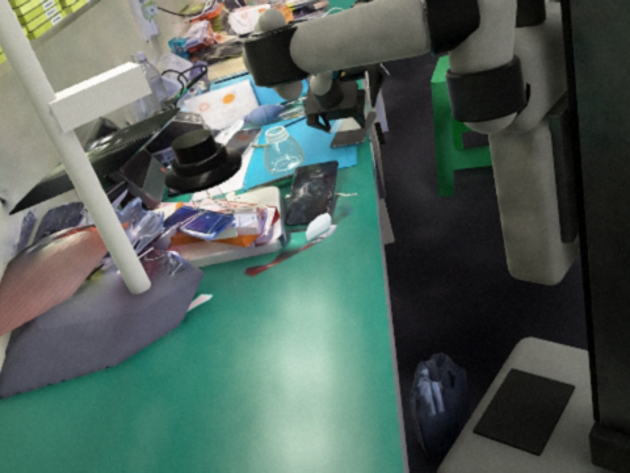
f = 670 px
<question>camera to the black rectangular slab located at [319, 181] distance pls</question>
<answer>approx. 1.221 meters</answer>
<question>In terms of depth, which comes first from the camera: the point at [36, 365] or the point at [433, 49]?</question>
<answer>the point at [433, 49]</answer>
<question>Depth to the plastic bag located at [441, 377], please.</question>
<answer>approx. 1.595 meters</answer>
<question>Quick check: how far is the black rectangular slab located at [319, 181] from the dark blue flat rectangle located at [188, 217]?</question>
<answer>approx. 0.245 meters</answer>
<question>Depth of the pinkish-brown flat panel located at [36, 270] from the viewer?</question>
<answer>approx. 1.005 meters</answer>
